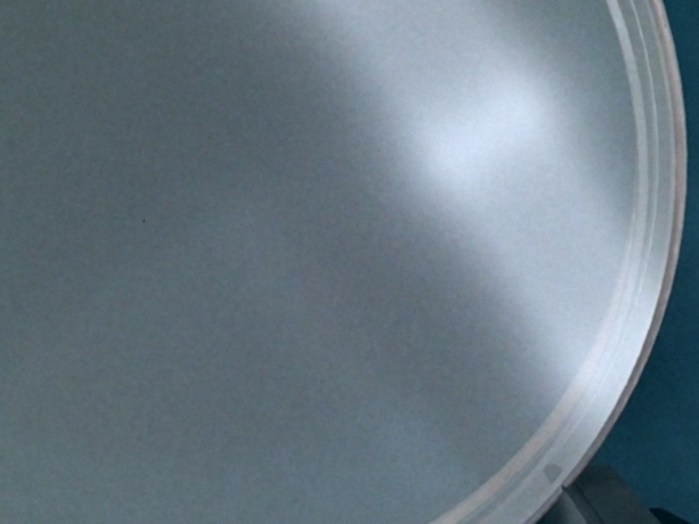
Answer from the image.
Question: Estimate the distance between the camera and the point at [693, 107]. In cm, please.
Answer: ~11.2 centimetres

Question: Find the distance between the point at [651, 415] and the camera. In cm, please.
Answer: ~12.4 centimetres

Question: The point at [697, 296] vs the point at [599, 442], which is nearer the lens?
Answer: the point at [599, 442]

